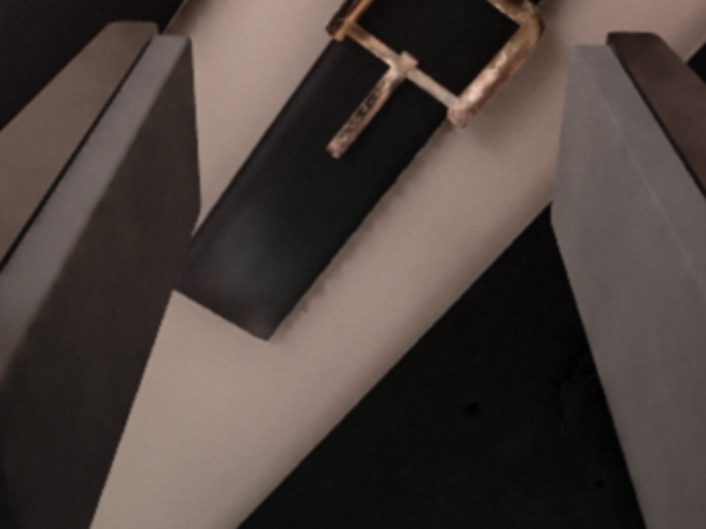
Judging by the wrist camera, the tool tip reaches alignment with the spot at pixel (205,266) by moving down.
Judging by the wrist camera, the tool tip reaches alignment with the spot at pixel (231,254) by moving down.
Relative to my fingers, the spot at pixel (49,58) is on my left.
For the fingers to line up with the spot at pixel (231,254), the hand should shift 2.2 centimeters left.
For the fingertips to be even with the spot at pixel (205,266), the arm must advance 4.7 centimeters.
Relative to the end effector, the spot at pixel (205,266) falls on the left.
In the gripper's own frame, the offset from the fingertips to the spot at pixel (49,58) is 4.6 centimeters left, 1.1 centimeters down and 4.6 centimeters forward.
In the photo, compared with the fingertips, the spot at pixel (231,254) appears lower.
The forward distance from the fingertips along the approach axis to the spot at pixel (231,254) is 4.7 centimeters.
